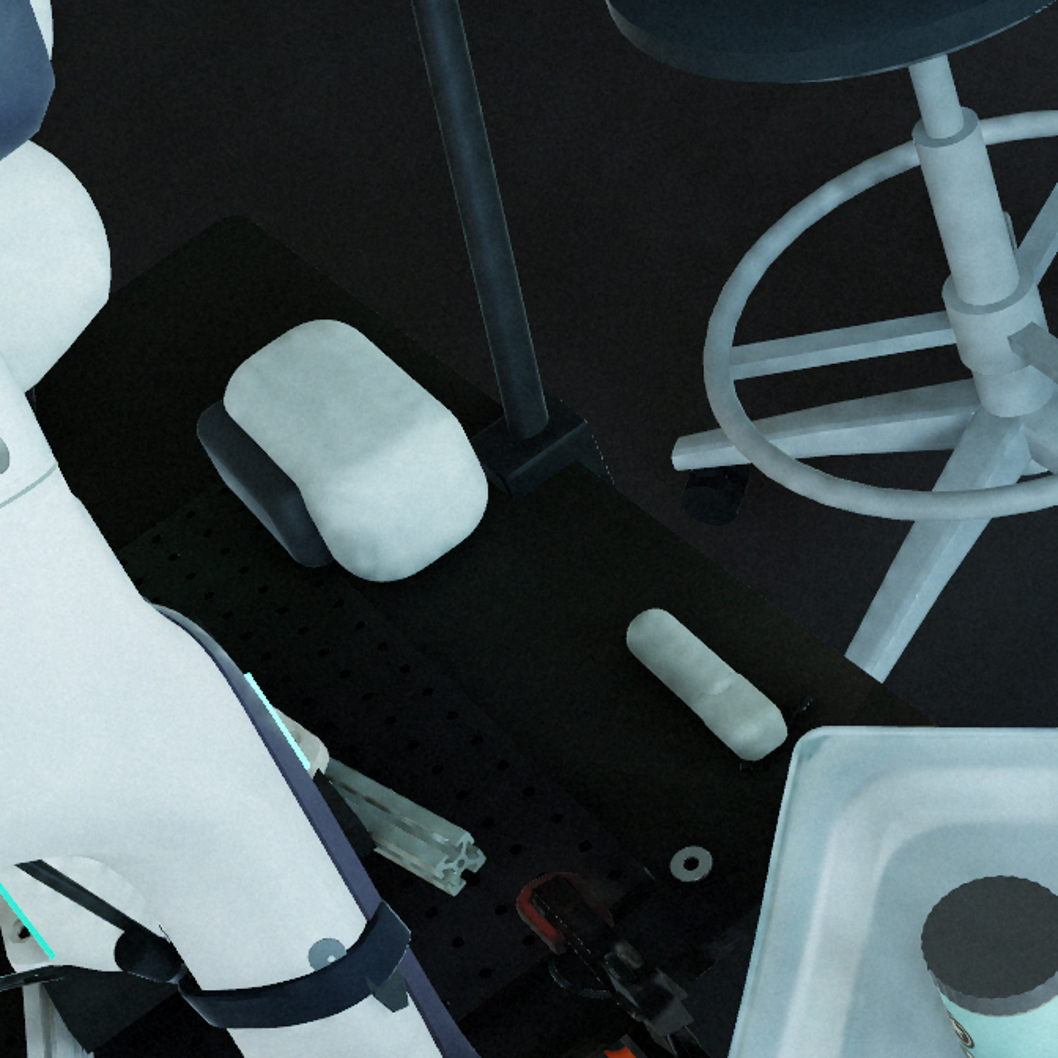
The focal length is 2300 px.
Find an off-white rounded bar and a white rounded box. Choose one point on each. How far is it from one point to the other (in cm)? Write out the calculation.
Off-white rounded bar: at (739, 718), depth ~ 110.1 cm
White rounded box: at (323, 493), depth ~ 126.3 cm
Difference across the image ~ 22.2 cm
Depth difference = 126.3 - 110.1 = 16.2 cm
Distance = sqrt(difference across the image**2 + depth difference**2) = sqrt(22.2**2 + 16.2**2) = 27.5 cm
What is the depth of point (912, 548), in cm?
198.5
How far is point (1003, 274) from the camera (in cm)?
191.2
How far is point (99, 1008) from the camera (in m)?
1.097
